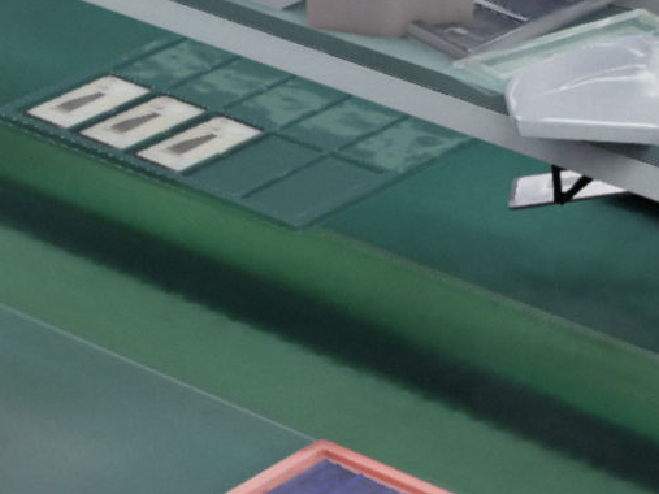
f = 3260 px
Can you tell me whether the surface at x=265, y=473 or the clear plastic tray located at x=324, y=129 is closer to the camera? Return JSON. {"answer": "surface at x=265, y=473"}
How much distance separates the camera from the green conveyor belt located at x=235, y=295, in feet? A rough figure will do. Return JSON. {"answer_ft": 12}
How far is the clear plastic tray located at x=324, y=129 away from the surface at x=558, y=460, in feet? A rough figure will do. Return JSON. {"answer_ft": 3}
What distance is the surface at x=482, y=460 from the camera at, in feet? A rough figure will do. Return JSON. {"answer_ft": 11}
For this image, determine the depth of the surface at x=486, y=342. (Unit: feet) A rough figure will do. Return JSON. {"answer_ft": 12}
What distance is the surface at x=477, y=411 from the camera at, in feet? A rough figure will do. Return JSON. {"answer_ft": 12}
